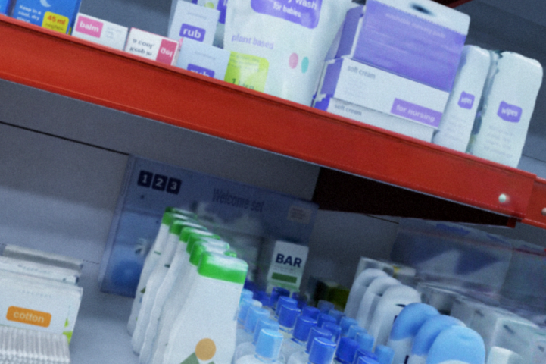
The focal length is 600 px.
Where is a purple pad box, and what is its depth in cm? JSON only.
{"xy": [397, 35], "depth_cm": 59.9}
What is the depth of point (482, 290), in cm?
111.7
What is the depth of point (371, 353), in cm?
67.9
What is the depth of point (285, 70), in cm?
58.4
